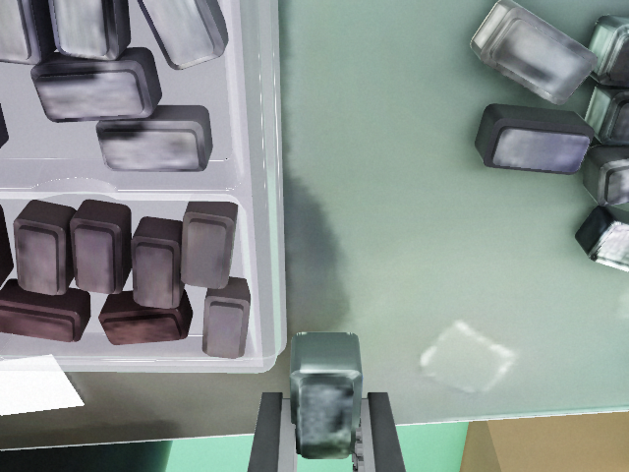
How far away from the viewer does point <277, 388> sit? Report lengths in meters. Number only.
0.218

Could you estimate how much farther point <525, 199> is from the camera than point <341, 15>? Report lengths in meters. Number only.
0.030

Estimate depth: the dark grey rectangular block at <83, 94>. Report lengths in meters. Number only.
0.130

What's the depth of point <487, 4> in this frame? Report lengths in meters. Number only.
0.136

